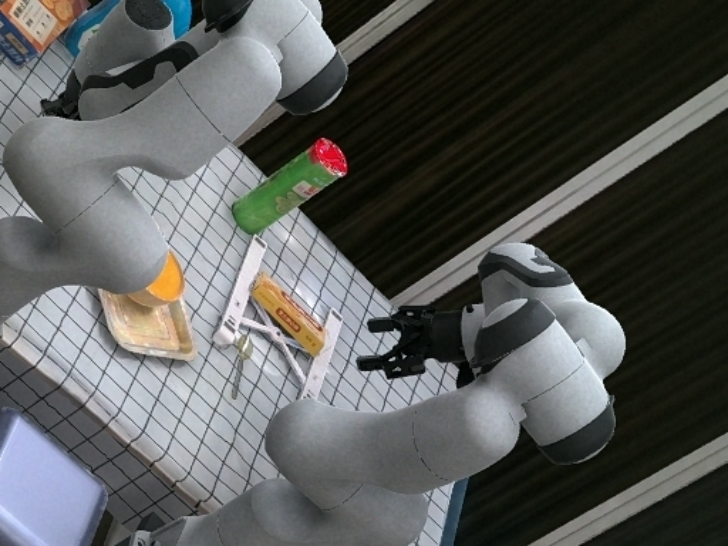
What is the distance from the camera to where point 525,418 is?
2901mm

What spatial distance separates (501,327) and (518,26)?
1446 millimetres

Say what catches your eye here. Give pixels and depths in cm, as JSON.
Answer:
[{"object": "translucent spoon", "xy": [245, 339], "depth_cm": 367.8}, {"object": "white folding stand", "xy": [322, 359], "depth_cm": 379.6}, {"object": "green can", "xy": [273, 191], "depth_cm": 379.1}, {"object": "yellow snack box", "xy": [265, 292], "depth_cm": 372.9}]

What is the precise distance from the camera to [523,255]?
10.667 feet

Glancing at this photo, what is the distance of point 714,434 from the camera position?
12.888 feet

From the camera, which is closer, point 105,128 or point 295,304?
point 105,128

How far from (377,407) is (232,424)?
0.387 m

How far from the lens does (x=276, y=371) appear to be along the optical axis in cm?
371.5

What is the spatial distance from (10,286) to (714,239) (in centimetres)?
140.2

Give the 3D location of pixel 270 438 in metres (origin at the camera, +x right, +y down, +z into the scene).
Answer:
(-0.121, 0.214, 3.035)

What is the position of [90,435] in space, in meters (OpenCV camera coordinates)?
(-0.395, 0.235, 3.380)

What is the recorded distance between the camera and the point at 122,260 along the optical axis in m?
2.928

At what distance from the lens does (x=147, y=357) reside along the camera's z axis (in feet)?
11.444

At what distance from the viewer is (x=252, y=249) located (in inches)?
149.92

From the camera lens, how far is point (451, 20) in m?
4.329

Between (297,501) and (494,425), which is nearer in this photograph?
(494,425)

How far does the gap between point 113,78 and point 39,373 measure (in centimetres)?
43.1

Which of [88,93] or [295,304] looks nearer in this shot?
[88,93]
